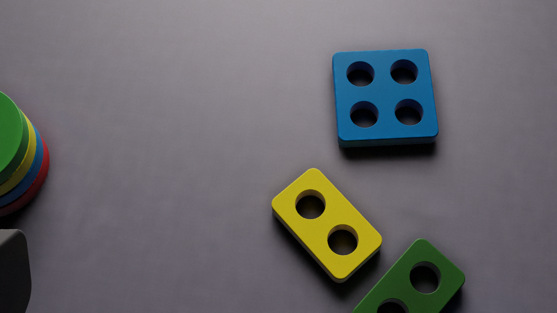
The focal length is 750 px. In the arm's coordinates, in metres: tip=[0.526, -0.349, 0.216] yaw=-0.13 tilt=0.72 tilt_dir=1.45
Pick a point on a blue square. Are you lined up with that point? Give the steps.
Blue square: at (382, 61)
Where the gripper would land, going straight down: below the picture
Offset right in the picture ~ 0.033 m
Offset up in the picture ~ 0.133 m
Picture right, in the arm's axes = (cos(yaw), sin(yaw)) = (cos(-0.13), sin(-0.13)) = (0.992, -0.130)
Picture up, in the arm's axes = (-sin(yaw), cos(yaw)) = (0.130, 0.992)
Move = offset right * picture right + offset up * picture up = 0.033 * (0.992, -0.130) + 0.133 * (0.130, 0.992) = (0.050, 0.128) m
Target = tip + move = (0.526, -0.349) + (0.050, 0.128) = (0.576, -0.221) m
Distance to move = sqrt(0.050**2 + 0.128**2) = 0.137 m
Lined up (within 0.02 m)? 0.137 >= 0.02, so no
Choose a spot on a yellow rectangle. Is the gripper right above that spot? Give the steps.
Yellow rectangle: at (342, 266)
Where the gripper would land, going straight down: below the picture
Offset right in the picture ~ 0.011 m
Offset up in the picture ~ 0.040 m
Picture right, in the arm's axes = (cos(yaw), sin(yaw)) = (cos(-0.13), sin(-0.13)) = (0.992, -0.130)
Picture up, in the arm's axes = (-sin(yaw), cos(yaw)) = (0.130, 0.992)
Move = offset right * picture right + offset up * picture up = 0.011 * (0.992, -0.130) + 0.040 * (0.130, 0.992) = (0.016, 0.038) m
Target = tip + move = (0.526, -0.349) + (0.016, 0.038) = (0.542, -0.311) m
Distance to move = sqrt(0.016**2 + 0.038**2) = 0.041 m
Lined up (within 0.02 m)? 0.041 >= 0.02, so no
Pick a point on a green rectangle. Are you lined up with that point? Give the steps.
Green rectangle: at (401, 287)
Where the gripper would land, going straight down: below the picture
Offset right in the picture ~ 0.034 m
Offset up in the picture ~ 0.032 m
Picture right, in the arm's axes = (cos(yaw), sin(yaw)) = (cos(-0.13), sin(-0.13)) = (0.992, -0.130)
Picture up, in the arm's axes = (-sin(yaw), cos(yaw)) = (0.130, 0.992)
Move = offset right * picture right + offset up * picture up = 0.034 * (0.992, -0.130) + 0.032 * (0.130, 0.992) = (0.038, 0.027) m
Target = tip + move = (0.526, -0.349) + (0.038, 0.027) = (0.564, -0.322) m
Distance to move = sqrt(0.038**2 + 0.027**2) = 0.047 m
Lined up (within 0.02 m)? 0.047 >= 0.02, so no
